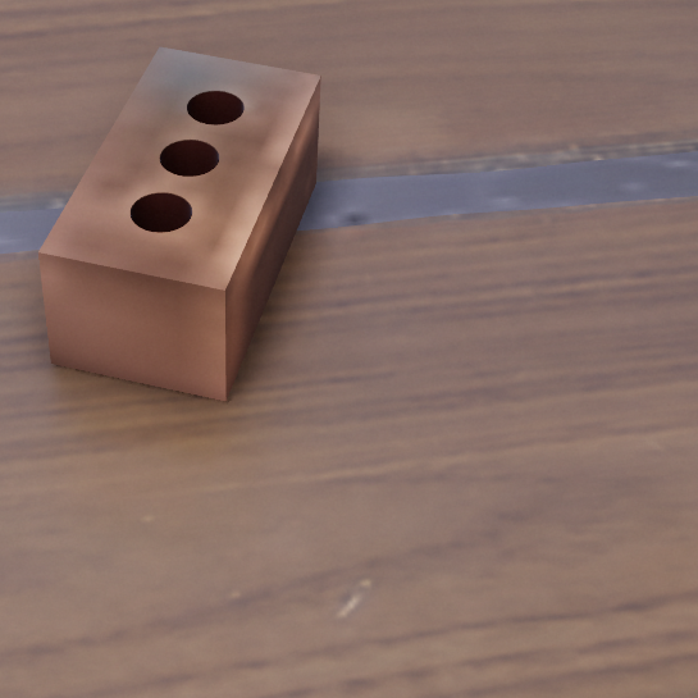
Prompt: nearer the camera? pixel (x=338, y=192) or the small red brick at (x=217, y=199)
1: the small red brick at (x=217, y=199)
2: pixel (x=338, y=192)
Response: 1

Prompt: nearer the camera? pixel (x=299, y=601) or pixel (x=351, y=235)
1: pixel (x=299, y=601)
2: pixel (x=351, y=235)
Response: 1

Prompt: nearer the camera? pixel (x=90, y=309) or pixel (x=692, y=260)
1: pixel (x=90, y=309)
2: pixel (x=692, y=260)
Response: 1

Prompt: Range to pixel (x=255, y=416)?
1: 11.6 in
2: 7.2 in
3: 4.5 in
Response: 1

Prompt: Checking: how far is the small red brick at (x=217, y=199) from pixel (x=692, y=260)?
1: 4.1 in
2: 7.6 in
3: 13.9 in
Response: 1

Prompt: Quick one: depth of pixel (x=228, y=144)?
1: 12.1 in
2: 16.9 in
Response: 1

